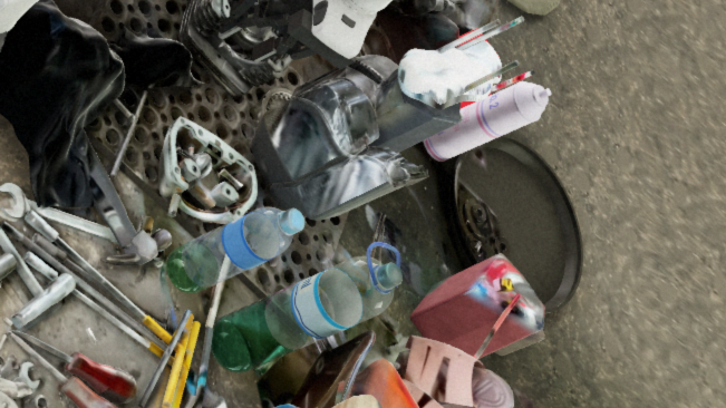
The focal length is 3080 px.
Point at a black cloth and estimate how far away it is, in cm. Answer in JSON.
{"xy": [50, 65], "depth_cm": 369.3}
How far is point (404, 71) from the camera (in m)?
3.90
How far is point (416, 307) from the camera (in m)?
4.24
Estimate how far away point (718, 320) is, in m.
4.78
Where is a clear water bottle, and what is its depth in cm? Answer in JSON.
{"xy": [239, 255], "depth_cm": 380.0}
